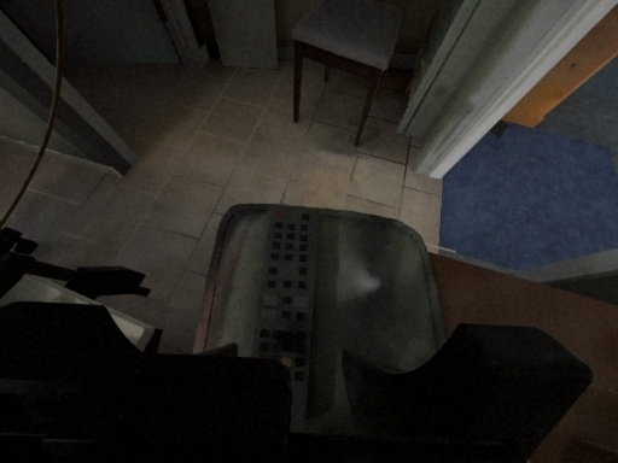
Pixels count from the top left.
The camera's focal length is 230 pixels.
Is the spot at (369, 306) less than 5 inches from where the fingers end?
Options: No | Yes
Answer: Yes
The spot at (367, 333), left of the hand or right of it?
Options: left | right
Answer: right
Please find the distance between the spot at (9, 293) and the gripper's fingertips.
Options: 30.5 inches | 16.8 inches
Answer: 16.8 inches
Question for the scene: gripper goes 4 inches ahead in its facing direction — is the spot at (367, 333) still beyond it?
Options: Yes | No
Answer: No
